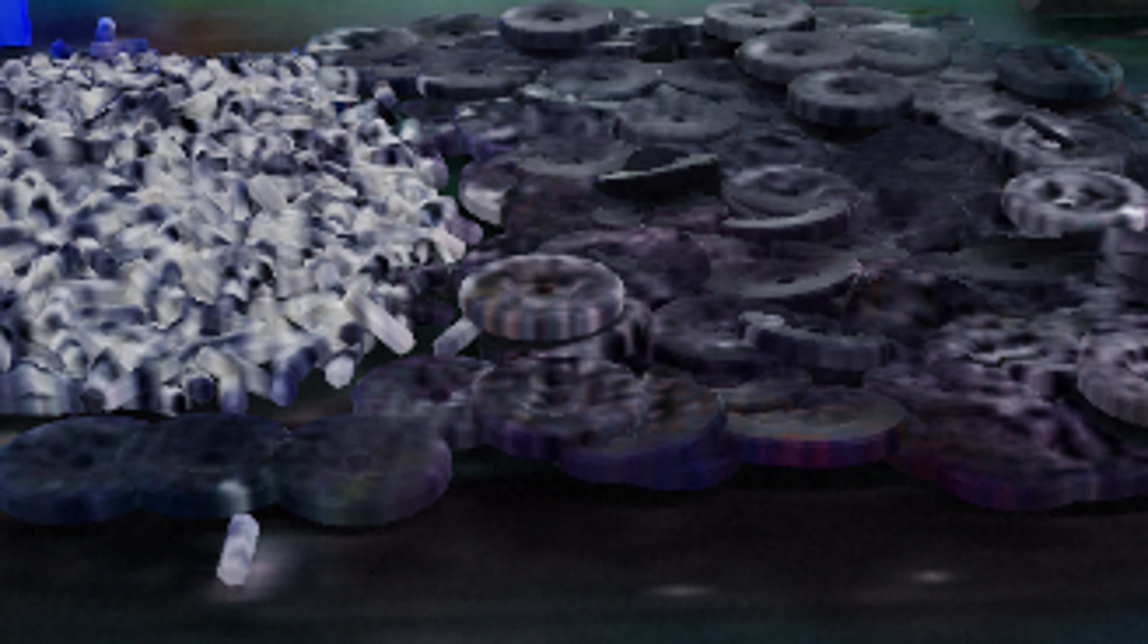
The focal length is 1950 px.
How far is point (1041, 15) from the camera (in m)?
0.36
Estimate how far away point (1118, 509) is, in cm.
21.0
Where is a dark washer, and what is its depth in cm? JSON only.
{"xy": [866, 85], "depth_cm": 30.7}
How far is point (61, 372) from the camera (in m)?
0.23
